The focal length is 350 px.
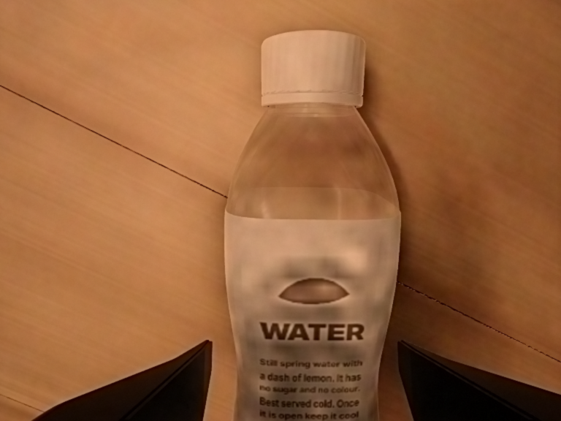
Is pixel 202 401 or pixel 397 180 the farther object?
pixel 397 180

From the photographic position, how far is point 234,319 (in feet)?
0.37

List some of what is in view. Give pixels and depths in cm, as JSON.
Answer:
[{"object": "white bottle", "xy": [326, 168], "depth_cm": 9.9}]

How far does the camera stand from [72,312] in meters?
0.17

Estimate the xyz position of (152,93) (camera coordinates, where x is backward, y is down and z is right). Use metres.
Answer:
(-0.145, -0.049, -0.053)

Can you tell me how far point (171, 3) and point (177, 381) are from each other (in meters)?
0.14

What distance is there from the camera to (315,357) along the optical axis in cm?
10.9

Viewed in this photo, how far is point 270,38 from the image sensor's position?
0.10m

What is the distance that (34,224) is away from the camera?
15.8 cm

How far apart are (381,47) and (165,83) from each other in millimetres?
90

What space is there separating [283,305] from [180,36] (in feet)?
0.37

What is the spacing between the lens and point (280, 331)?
0.11m

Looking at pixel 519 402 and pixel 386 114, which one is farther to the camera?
pixel 386 114

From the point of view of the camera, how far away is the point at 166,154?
0.15 metres

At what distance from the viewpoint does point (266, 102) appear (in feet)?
0.36

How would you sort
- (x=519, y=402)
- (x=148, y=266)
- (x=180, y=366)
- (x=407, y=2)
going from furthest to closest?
(x=148, y=266)
(x=407, y=2)
(x=180, y=366)
(x=519, y=402)

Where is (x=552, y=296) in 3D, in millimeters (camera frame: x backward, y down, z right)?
(-165, 41, 129)

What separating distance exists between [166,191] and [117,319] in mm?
69
